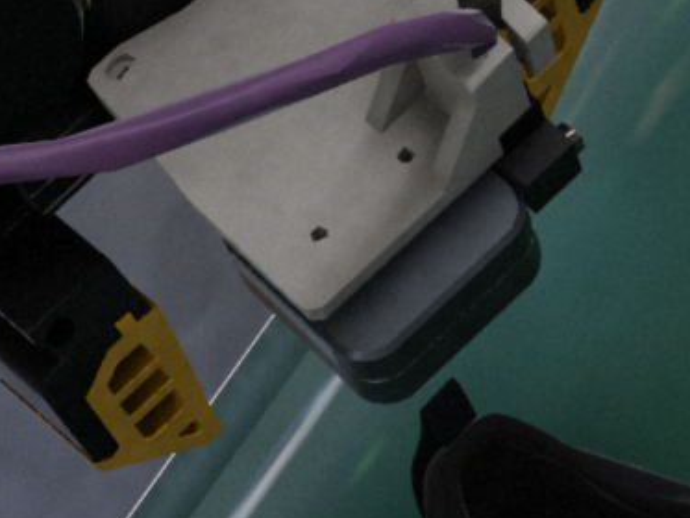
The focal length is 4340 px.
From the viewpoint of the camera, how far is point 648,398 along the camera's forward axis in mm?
1054

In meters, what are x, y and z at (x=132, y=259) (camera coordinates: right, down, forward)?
(-0.053, 0.000, 1.073)

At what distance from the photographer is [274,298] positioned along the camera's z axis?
73.6cm

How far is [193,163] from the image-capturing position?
0.734 m

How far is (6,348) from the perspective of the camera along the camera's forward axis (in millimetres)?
788

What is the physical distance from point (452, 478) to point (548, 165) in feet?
0.712

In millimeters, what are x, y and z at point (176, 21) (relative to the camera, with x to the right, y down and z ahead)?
(-29, -41, 757)

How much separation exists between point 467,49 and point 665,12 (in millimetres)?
415

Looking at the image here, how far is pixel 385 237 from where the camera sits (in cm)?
72.3

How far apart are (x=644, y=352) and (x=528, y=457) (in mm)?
104

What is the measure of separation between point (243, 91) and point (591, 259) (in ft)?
1.399

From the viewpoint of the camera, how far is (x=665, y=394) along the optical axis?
3.457 feet

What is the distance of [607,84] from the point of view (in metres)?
1.107

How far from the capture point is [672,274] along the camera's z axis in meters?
1.072

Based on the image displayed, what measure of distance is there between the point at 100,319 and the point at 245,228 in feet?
0.195

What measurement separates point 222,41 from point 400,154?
41 millimetres

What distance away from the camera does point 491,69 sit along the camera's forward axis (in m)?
0.705

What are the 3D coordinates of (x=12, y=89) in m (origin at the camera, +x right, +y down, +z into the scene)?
(-0.051, -0.026, 0.671)
